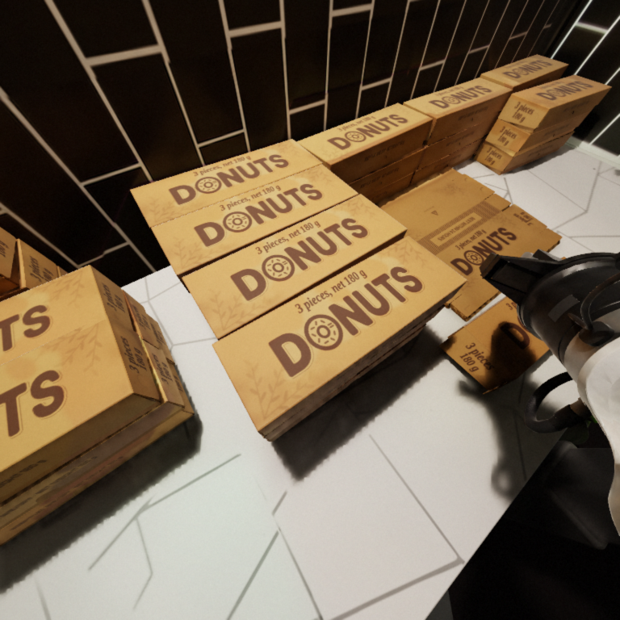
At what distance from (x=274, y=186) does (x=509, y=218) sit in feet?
1.818

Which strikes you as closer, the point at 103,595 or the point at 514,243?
the point at 103,595

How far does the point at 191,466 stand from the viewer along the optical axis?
32.0 cm

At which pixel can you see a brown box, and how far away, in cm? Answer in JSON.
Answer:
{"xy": [488, 159], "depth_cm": 67.2}

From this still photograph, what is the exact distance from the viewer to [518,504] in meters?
0.497

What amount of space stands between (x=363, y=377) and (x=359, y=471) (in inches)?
4.95

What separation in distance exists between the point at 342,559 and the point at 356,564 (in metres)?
0.016

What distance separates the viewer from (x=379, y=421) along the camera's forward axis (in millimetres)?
352

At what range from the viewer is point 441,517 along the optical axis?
30.0cm

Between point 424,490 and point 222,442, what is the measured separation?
275mm

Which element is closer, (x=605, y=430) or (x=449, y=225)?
(x=605, y=430)

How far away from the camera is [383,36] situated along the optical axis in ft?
1.342

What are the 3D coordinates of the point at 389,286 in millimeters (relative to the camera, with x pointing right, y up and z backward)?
(91, 26, -276)

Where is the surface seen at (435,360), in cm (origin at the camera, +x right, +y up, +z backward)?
(20.9, -8.4, -40.1)

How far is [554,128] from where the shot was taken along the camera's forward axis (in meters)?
0.617

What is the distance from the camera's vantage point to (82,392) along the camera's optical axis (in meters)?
0.210

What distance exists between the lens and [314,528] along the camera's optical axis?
29.2 centimetres

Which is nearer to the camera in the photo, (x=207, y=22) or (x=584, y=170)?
(x=207, y=22)
